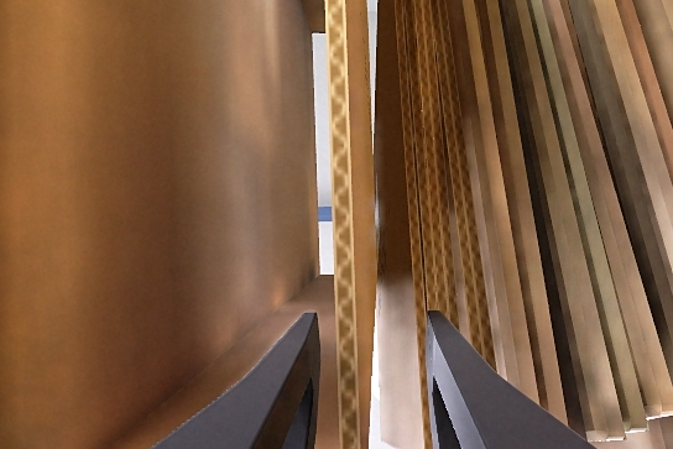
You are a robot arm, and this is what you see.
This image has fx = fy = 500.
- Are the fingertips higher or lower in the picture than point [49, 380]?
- The fingertips are higher in the picture.
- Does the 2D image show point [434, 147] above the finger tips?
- Yes.
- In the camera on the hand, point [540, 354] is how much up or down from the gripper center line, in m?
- Just 0.037 m down.
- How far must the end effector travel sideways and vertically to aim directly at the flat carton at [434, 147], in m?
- 0.027 m to the right and 0.001 m up in the gripper's own frame.
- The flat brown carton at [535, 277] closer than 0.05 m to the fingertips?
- No
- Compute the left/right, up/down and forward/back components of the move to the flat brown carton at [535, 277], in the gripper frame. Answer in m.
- The TCP reaches the flat brown carton at [535, 277] after a tool-frame translation of 0.056 m to the right, 0.021 m down and 0.049 m forward.
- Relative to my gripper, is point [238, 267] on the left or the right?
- I'd say left.
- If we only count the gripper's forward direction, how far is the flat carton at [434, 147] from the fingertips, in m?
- It's 0.114 m.
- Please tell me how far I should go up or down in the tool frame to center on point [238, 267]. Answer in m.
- For the arm to point straight at point [238, 267], its up/down shift in the end effector's frame is 0.075 m down.
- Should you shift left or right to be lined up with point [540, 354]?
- right
